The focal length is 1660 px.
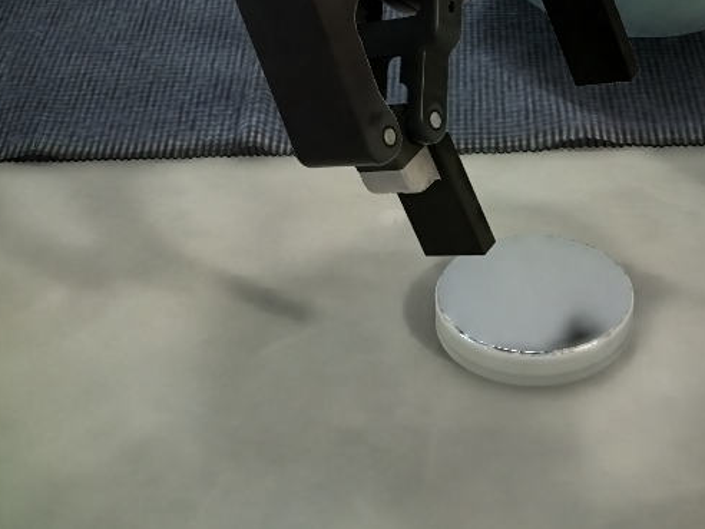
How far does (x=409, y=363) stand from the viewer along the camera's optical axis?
0.52 m

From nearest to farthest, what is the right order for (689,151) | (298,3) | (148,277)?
1. (298,3)
2. (148,277)
3. (689,151)

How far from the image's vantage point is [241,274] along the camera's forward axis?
0.56 metres

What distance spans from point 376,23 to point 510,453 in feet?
0.44

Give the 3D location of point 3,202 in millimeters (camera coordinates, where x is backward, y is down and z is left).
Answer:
(-608, -22, 127)

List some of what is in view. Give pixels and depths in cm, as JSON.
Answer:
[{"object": "silver lid", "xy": [506, 334], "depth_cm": 50.9}]

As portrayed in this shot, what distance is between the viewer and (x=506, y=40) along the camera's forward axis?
0.68m

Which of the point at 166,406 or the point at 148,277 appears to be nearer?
the point at 166,406

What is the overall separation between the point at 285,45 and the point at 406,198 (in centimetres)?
6.6

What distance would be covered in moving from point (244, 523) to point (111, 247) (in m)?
0.15

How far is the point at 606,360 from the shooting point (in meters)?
0.51

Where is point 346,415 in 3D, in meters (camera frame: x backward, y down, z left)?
(-0.505, 0.046, 0.002)

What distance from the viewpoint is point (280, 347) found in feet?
1.75

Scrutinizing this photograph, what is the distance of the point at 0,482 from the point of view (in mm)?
490

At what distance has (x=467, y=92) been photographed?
2.122 feet

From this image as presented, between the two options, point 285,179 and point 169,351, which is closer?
point 169,351

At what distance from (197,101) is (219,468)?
0.677 feet

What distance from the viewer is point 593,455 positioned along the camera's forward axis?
48.4cm
